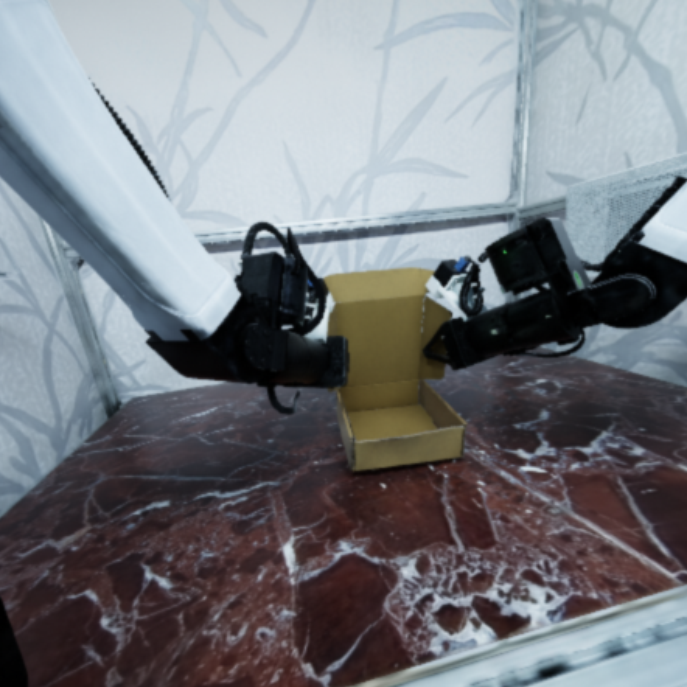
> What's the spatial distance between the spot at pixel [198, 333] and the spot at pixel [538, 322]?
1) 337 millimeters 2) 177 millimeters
1) 337 millimeters
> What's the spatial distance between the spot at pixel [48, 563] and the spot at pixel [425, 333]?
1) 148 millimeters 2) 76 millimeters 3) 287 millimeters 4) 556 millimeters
4) 556 millimeters
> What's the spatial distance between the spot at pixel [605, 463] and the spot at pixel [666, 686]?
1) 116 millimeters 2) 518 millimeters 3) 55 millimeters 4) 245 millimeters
4) 245 millimeters
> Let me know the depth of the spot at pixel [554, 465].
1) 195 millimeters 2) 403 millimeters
2) 403 millimeters
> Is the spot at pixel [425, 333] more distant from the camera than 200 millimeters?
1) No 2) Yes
2) Yes
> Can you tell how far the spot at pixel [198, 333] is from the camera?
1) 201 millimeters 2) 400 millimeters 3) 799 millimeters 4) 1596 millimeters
1) 201 millimeters
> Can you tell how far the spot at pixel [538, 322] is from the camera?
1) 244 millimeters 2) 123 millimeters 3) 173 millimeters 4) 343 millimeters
4) 343 millimeters
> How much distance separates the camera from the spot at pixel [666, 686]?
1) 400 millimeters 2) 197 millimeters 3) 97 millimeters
2) 197 millimeters
